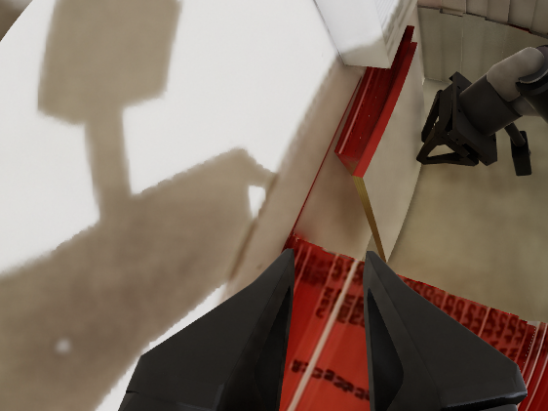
To grasp the spot at [524, 4], the jaws have to slide right.
To bring the tool in line with the spot at [457, 122], nudge it right.
Depth-wise, along the approach, the spot at [457, 122] lies in front of the fingers by 7 in.
